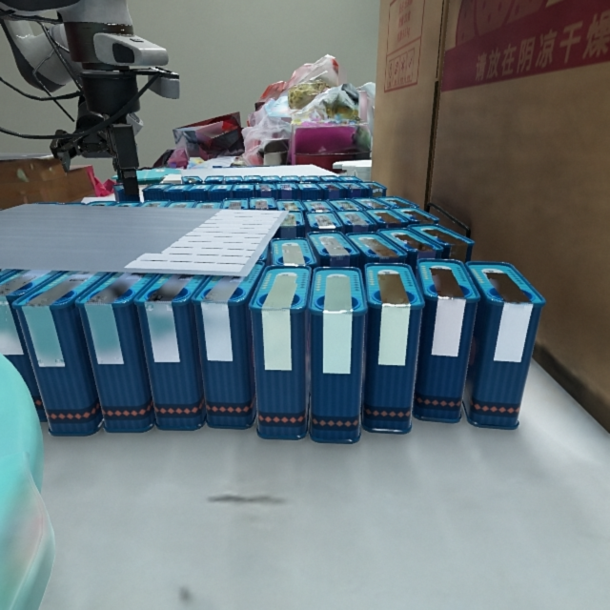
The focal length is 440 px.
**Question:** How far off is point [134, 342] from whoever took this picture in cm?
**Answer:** 27.3cm.

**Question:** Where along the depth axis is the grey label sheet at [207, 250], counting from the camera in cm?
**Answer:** 35.5cm.

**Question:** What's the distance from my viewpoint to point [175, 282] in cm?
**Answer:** 29.4cm.

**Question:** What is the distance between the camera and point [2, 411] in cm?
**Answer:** 13.4cm.

